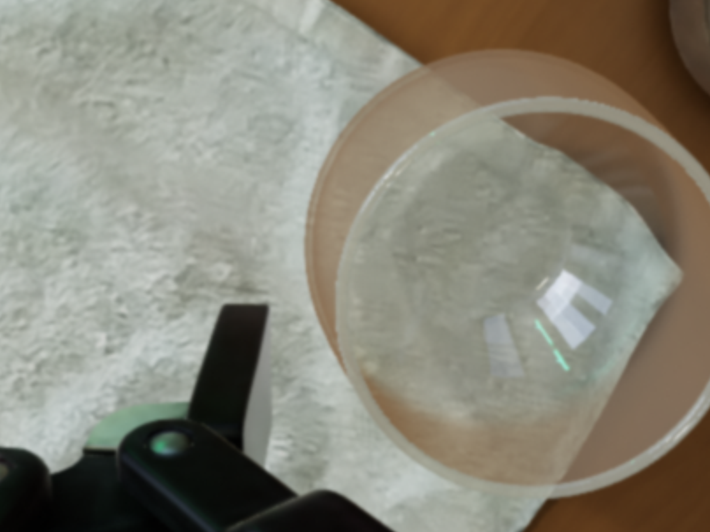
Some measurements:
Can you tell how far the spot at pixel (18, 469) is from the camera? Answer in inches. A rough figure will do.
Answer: Maybe 4 in.
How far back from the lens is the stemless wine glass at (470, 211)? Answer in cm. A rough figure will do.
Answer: Depth: 27 cm.
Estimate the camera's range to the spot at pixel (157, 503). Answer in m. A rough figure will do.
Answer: About 0.10 m.
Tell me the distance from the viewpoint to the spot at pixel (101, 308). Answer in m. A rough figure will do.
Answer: Roughly 0.29 m from the viewpoint.
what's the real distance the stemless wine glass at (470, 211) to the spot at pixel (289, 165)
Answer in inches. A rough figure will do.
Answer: It comes to 2 in.
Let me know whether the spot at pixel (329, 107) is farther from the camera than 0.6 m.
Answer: no
